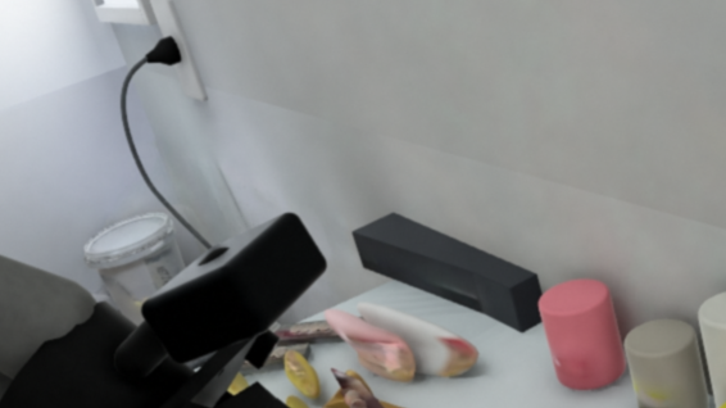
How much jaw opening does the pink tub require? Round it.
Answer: Approximately 4 centimetres.
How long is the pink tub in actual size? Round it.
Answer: Approximately 6 centimetres.
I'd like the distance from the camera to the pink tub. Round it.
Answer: Approximately 47 centimetres.
